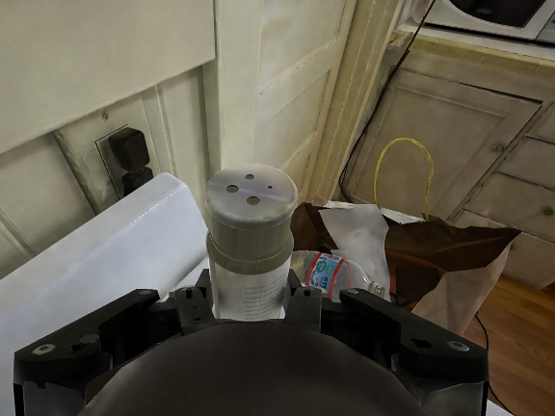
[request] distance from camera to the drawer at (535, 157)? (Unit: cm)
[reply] Approximately 115.7 cm
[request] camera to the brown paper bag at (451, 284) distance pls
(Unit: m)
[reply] Approximately 0.426 m
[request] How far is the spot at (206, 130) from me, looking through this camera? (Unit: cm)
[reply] Approximately 36.3 cm
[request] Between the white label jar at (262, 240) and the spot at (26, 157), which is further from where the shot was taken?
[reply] The spot at (26, 157)
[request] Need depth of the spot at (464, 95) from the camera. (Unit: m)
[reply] Approximately 1.133 m
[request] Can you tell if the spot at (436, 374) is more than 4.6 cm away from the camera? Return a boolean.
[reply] True
